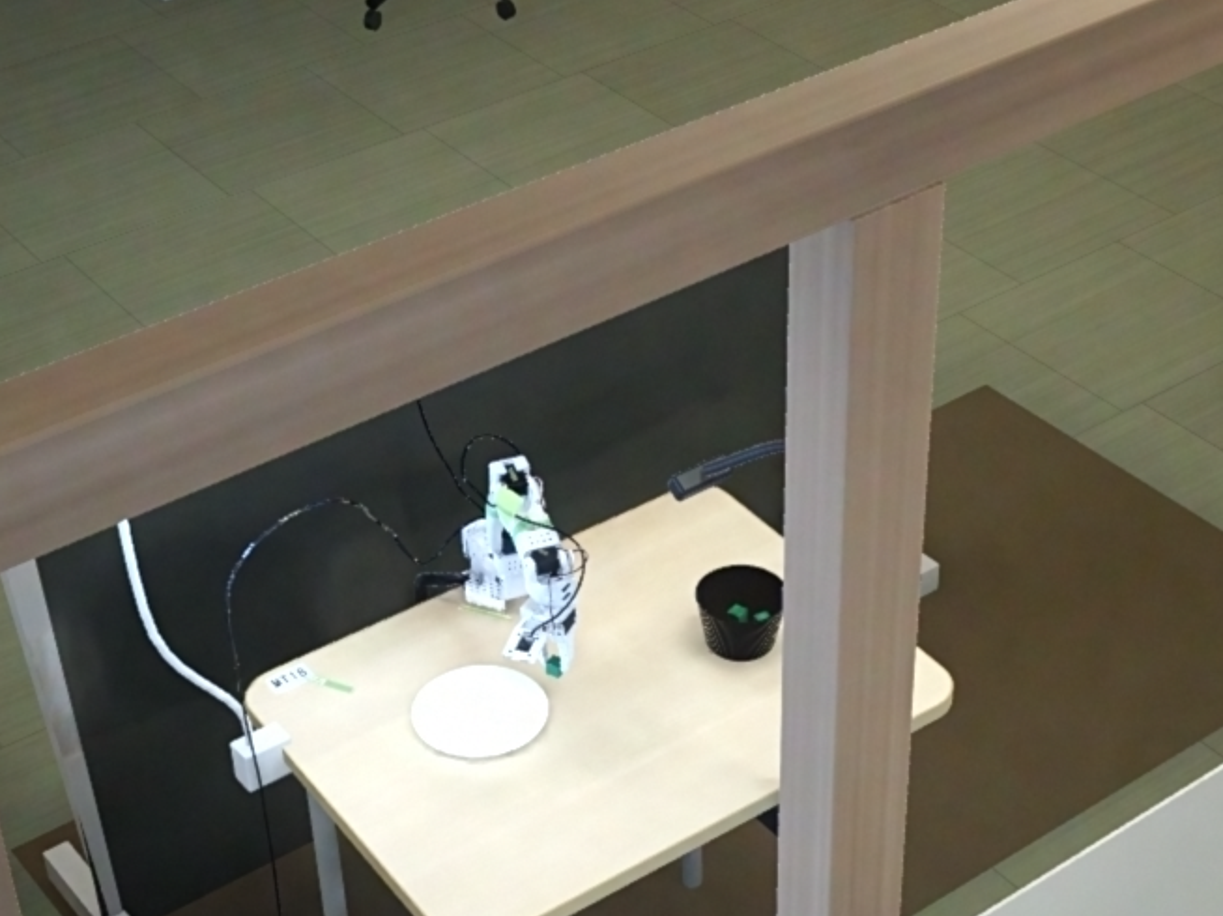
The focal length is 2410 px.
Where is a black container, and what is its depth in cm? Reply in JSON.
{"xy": [713, 610], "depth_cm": 331.3}
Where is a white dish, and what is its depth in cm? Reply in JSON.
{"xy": [481, 694], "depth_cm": 321.7}
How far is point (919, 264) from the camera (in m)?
1.744
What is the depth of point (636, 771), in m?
3.092
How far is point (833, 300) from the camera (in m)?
1.734
